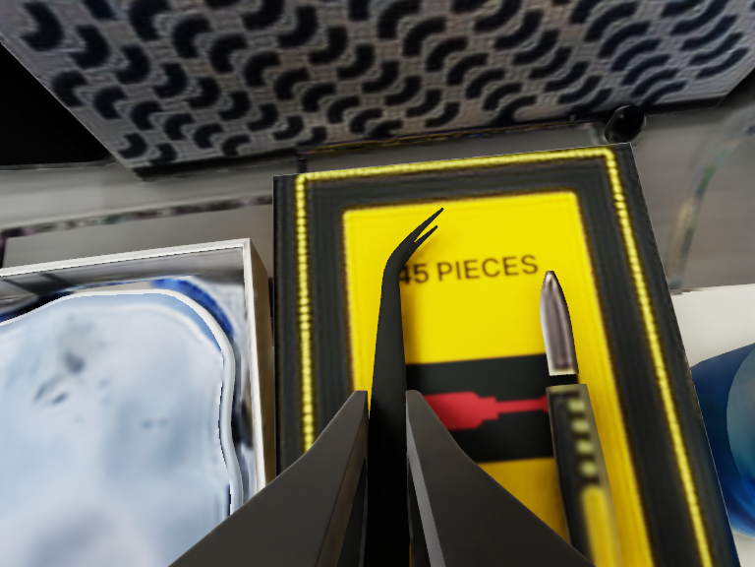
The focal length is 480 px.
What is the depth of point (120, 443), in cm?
13.0
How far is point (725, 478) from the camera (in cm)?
12.0
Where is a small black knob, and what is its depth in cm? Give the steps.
Pixel: (635, 117)
Edges: (613, 115), (636, 135)
Apparent span = √((636 − 613)² + (135 − 115)²) = 30 px
Real span ≈ 1.1 cm
Depth = focal length × real span ÷ apparent span = 480 × 1.1 ÷ 30 = 17.6 cm
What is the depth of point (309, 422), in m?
0.121
